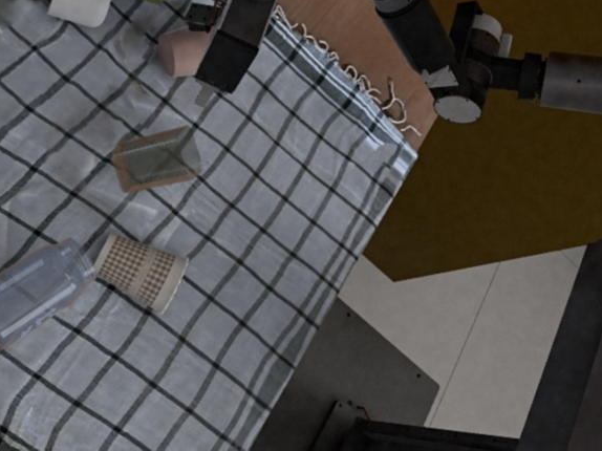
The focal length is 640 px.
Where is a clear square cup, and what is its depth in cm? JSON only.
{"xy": [177, 146], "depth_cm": 79.3}
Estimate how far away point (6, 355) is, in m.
0.696
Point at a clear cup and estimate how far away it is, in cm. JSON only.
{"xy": [57, 271], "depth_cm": 68.0}
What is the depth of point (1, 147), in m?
0.759
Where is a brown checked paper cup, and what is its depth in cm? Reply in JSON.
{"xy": [151, 276], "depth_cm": 73.1}
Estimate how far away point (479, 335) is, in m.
1.944
